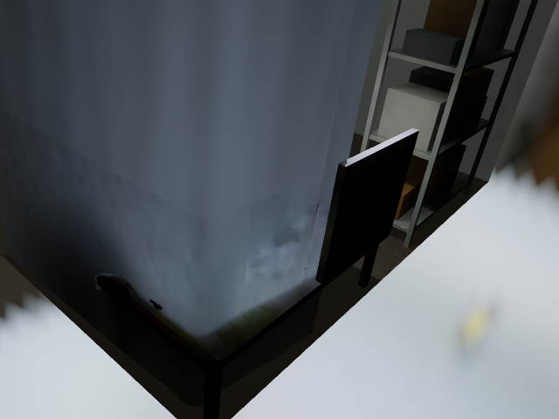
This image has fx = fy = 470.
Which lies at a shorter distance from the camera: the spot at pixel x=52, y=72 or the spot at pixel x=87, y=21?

spot at pixel x=87, y=21

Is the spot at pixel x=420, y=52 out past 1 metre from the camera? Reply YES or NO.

YES

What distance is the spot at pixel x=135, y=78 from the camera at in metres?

1.22

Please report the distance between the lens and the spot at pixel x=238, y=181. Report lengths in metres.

1.29

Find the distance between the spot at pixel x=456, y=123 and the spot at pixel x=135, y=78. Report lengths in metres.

2.00

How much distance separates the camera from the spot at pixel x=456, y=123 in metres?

2.66

